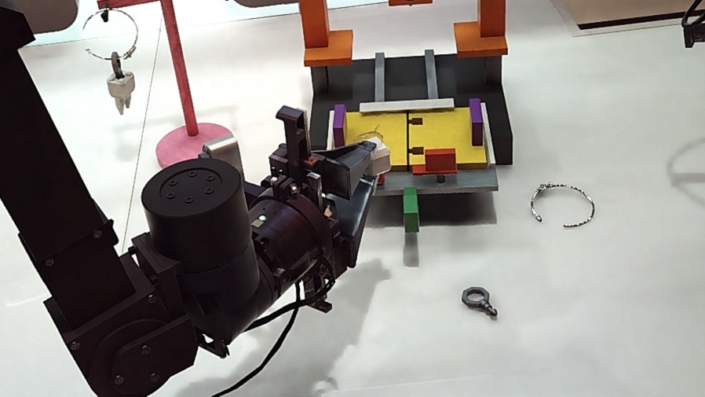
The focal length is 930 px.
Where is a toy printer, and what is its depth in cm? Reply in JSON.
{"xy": [475, 50], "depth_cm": 90.9}
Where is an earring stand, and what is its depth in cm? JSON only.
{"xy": [175, 146], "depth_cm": 98.4}
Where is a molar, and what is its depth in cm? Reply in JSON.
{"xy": [120, 86], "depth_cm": 91.4}
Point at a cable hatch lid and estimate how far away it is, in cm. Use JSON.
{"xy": [593, 7], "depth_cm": 114.4}
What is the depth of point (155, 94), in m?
1.10
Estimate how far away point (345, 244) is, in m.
0.67
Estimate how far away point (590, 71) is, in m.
1.02
